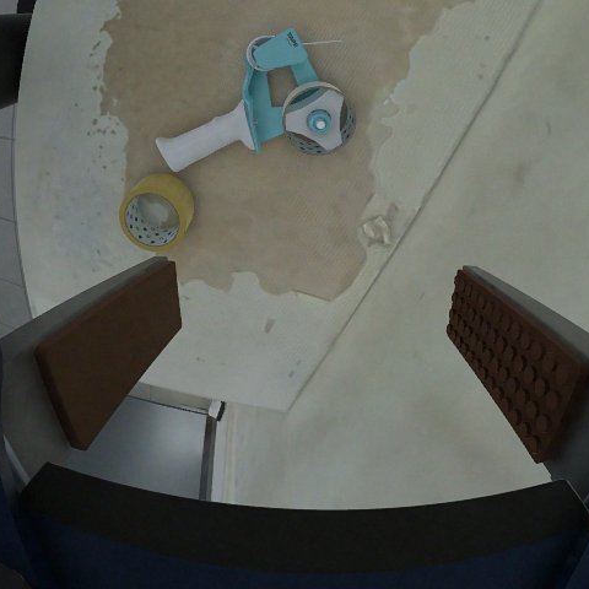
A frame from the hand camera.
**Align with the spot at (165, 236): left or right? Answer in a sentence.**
For alignment with the spot at (165, 236), the direction of travel is left.

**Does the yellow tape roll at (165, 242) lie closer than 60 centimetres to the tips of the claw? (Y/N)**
Y

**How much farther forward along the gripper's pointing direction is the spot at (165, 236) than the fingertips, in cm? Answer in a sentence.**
To be level with the spot at (165, 236), the gripper must still advance 34.2 centimetres.

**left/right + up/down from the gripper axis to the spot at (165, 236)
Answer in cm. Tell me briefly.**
Move 21.5 centimetres left and 3.7 centimetres down.

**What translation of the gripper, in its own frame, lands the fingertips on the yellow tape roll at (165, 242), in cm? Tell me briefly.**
You'd move 20.8 centimetres left, 4.2 centimetres down and 32.4 centimetres forward.

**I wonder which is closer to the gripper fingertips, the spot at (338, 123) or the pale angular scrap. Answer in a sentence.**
Looking at the spot at (338, 123) and the pale angular scrap, the one closer to the robot's fingers is the spot at (338, 123).

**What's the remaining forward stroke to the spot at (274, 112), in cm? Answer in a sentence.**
In the gripper's forward direction, the gap from the tips to the spot at (274, 112) measures 31.8 centimetres.

